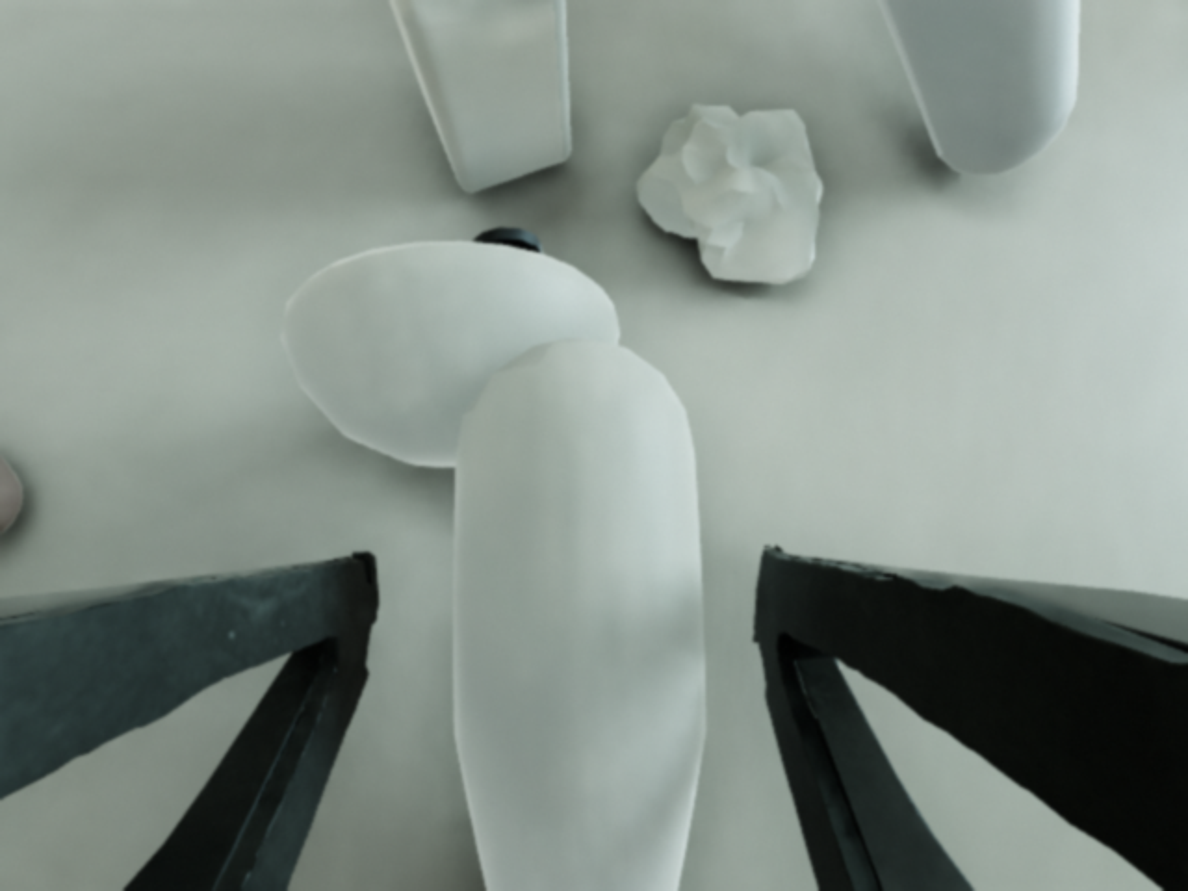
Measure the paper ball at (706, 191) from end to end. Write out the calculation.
Real size ≈ 4.1 cm
Edge pixels: (636, 188), (820, 198)
Size in the image = √((820 − 636)² + (198 − 188)²) = 184 px
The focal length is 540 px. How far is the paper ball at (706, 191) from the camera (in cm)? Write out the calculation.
Distance from the camera = focal length × real size ÷ size in the image = 540 × 4.1 ÷ 184 = 12.0 cm
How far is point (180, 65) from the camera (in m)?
0.140
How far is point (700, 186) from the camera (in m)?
0.116
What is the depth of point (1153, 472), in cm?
12.2
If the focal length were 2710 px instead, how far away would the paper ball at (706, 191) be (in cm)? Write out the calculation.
Distance from the camera = focal length × real size ÷ size in the image = 2710 × 4.1 ÷ 184 = 60.4 cm
